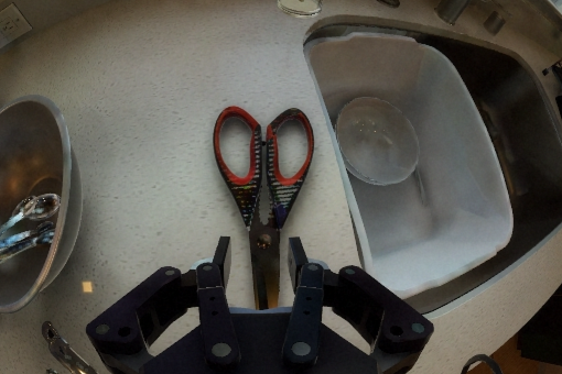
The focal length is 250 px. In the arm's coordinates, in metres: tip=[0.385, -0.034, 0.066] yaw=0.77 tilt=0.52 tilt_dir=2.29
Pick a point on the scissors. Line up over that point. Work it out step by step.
Scissors: pixel (278, 213)
Where the gripper would land: (258, 249)
Error right in the image ≈ 0.017 m
Error up in the image ≈ 0.029 m
Image right, in the arm's axes = (cos(yaw), sin(yaw)) = (cos(0.77), sin(0.77)) = (0.718, 0.696)
Image up, in the arm's axes = (-sin(yaw), cos(yaw)) = (-0.696, 0.718)
Move = error right × image right + error up × image up = 0.017 × (0.718, 0.696) + 0.029 × (-0.696, 0.718) = (-0.008, 0.033) m
New position = tip + move = (0.385, -0.034) + (-0.008, 0.033) = (0.377, -0.001) m
Length of the move = √((-0.008)² + 0.033²) = 0.034 m
Already lined up (within 0.02 m)? 0.034 ≥ 0.02, so no
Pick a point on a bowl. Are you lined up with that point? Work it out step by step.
Bowl: pixel (360, 128)
Where the gripper would land: (258, 249)
Error right in the image ≈ 0.211 m
Error up in the image ≈ 0.232 m
Image right, in the arm's axes = (cos(yaw), sin(yaw)) = (cos(0.77), sin(0.77)) = (0.718, 0.696)
Image up, in the arm's axes = (-sin(yaw), cos(yaw)) = (-0.696, 0.718)
Move = error right × image right + error up × image up = 0.211 × (0.718, 0.696) + 0.232 × (-0.696, 0.718) = (-0.010, 0.313) m
New position = tip + move = (0.385, -0.034) + (-0.010, 0.313) = (0.375, 0.279) m
Length of the move = √((-0.010)² + 0.313²) = 0.313 m
Lined up (within 0.02 m)? 0.313 ≥ 0.02, so no
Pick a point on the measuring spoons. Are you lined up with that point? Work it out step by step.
Measuring spoons: pixel (33, 205)
Where the gripper would land: (258, 249)
Error right in the image ≈ -0.234 m
Error up in the image ≈ 0.027 m
Image right, in the arm's axes = (cos(yaw), sin(yaw)) = (cos(0.77), sin(0.77)) = (0.718, 0.696)
Image up, in the arm's axes = (-sin(yaw), cos(yaw)) = (-0.696, 0.718)
Move = error right × image right + error up × image up = -0.234 × (0.718, 0.696) + 0.027 × (-0.696, 0.718) = (-0.187, -0.143) m
New position = tip + move = (0.385, -0.034) + (-0.187, -0.143) = (0.198, -0.177) m
Length of the move = √((-0.187)² + (-0.143)²) = 0.235 m
Lined up (within 0.02 m)? 0.235 ≥ 0.02, so no
